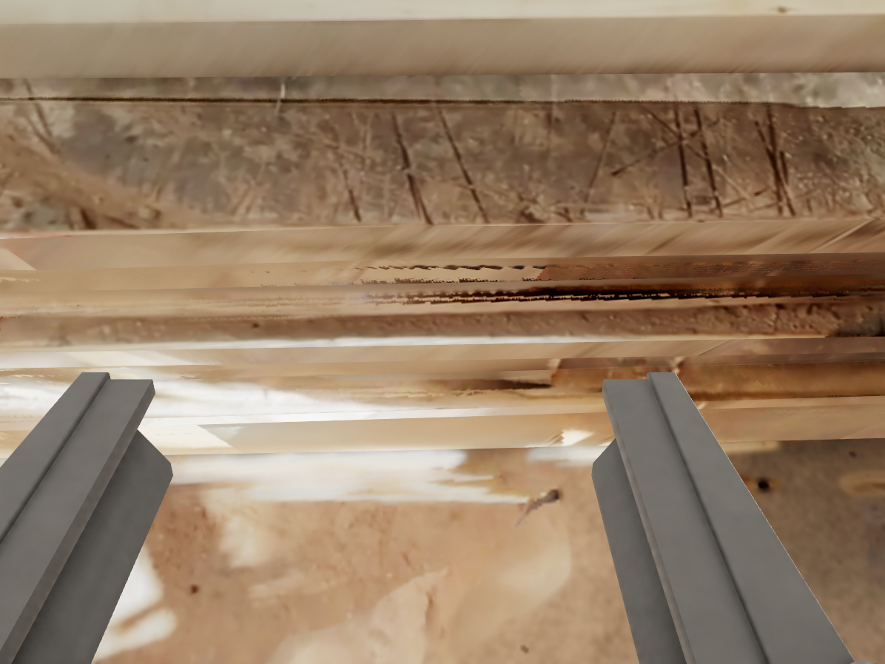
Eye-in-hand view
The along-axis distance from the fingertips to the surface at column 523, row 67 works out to 31 centimeters.
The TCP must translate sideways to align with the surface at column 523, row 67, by 6 centimeters right.
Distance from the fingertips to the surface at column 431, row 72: 31 centimeters.
